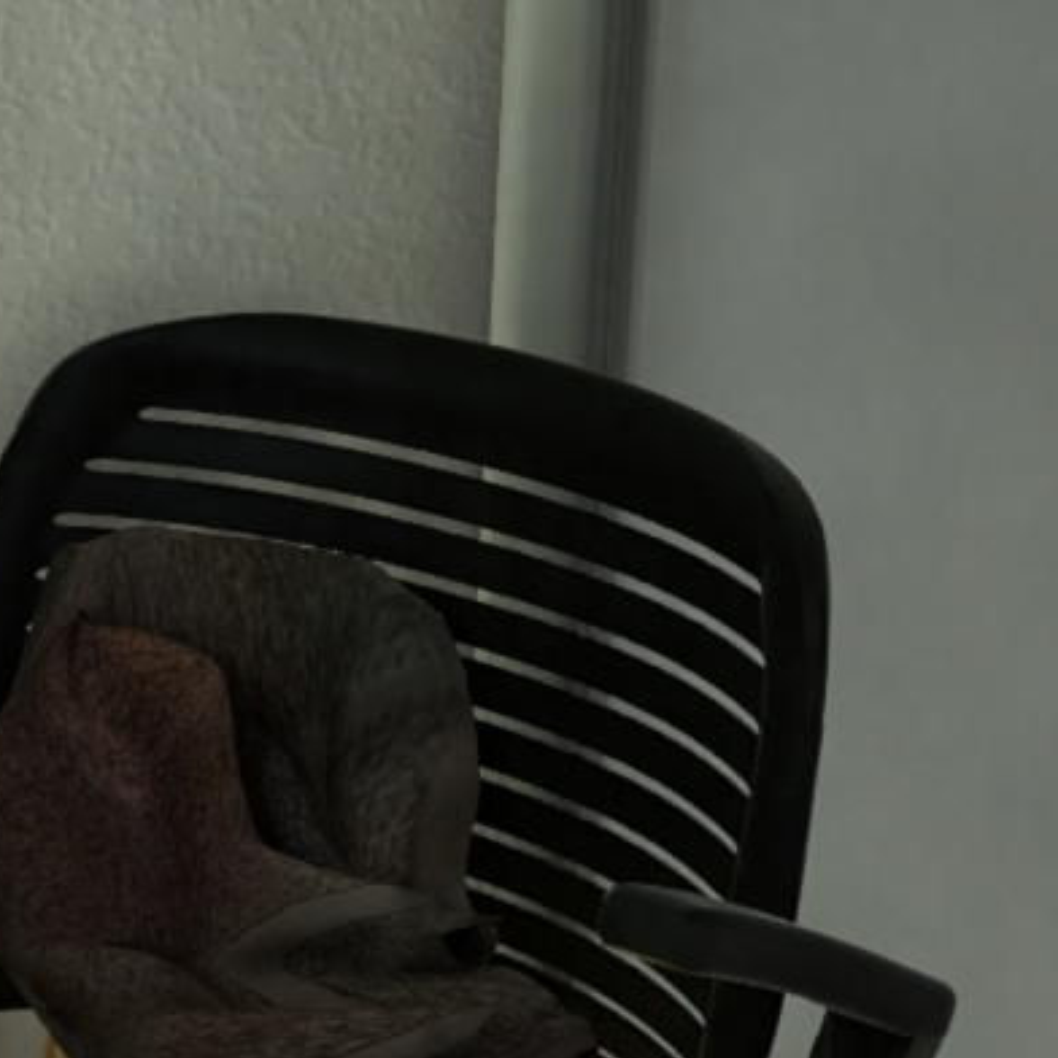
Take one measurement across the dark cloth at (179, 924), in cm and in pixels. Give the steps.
Physical size ~ 21.7 cm
Edge pixels: (13, 983), (474, 820)
Size in the image = sqrt((474 - 13)**2 + (983 - 820)**2) = 489 px
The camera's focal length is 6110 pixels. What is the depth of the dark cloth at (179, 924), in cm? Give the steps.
Depth = focal length * physical size / size in the image = 6110 * 21.7 / 489 = 271.1 cm
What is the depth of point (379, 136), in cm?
286.2
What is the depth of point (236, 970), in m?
2.672
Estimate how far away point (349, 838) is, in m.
2.721
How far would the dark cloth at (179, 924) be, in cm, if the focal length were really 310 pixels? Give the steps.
Depth = focal length * physical size / size in the image = 310 * 21.7 / 489 = 13.8 cm
